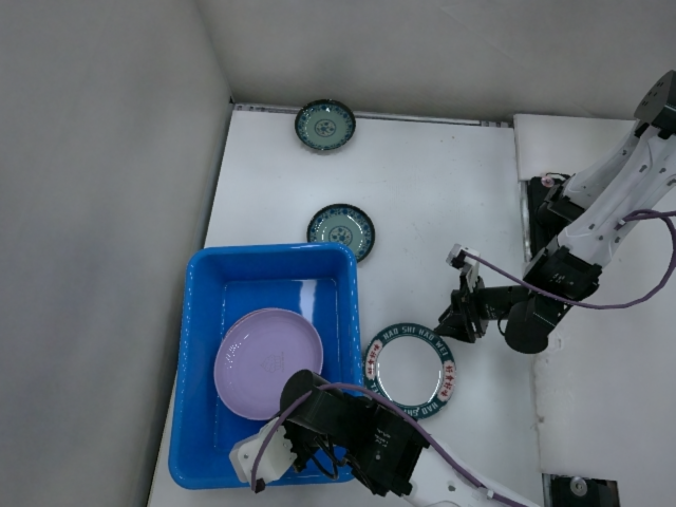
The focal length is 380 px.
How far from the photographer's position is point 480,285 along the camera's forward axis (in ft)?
2.179

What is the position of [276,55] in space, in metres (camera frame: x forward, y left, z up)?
(0.880, 0.142, 0.456)

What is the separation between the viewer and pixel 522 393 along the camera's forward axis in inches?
29.19

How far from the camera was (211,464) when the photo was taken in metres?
0.646

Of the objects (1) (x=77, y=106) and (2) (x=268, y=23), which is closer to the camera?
(1) (x=77, y=106)

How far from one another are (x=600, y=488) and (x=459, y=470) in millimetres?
510

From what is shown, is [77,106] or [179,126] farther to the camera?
[179,126]

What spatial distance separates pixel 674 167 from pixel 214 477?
29.42 inches

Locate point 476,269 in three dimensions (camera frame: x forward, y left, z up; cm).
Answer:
(65.3, -23.8, -2.8)

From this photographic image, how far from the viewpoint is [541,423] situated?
71.8cm

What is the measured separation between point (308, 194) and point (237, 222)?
0.176 meters

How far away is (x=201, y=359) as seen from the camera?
691mm

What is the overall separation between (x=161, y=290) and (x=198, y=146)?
0.327 meters

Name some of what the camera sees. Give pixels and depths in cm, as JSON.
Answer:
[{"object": "green patterned plate", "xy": [329, 123], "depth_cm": 95.4}]

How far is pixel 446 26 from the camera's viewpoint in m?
0.771

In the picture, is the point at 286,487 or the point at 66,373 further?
the point at 286,487

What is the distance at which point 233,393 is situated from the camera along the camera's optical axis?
26.48 inches

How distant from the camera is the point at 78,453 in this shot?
1.745 ft
